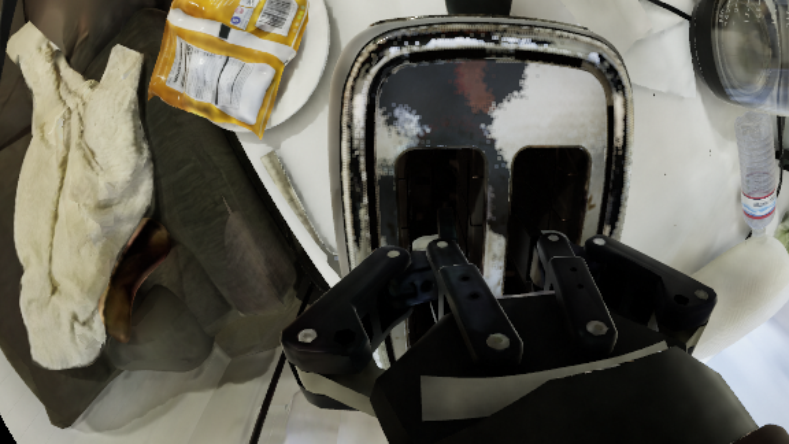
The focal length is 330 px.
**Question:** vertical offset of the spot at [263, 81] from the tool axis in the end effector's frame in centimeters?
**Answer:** up: 7.7 cm

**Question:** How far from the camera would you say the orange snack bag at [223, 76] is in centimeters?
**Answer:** 24.9 cm

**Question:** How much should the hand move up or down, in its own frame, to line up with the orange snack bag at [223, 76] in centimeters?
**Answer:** up: 8.6 cm

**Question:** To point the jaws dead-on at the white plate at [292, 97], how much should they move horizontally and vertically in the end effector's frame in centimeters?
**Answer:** left: 14.8 cm, then up: 5.9 cm

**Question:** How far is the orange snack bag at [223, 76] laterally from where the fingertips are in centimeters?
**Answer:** left: 20.5 cm

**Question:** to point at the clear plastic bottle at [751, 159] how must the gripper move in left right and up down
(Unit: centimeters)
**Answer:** right: 39.3 cm, then up: 1.4 cm

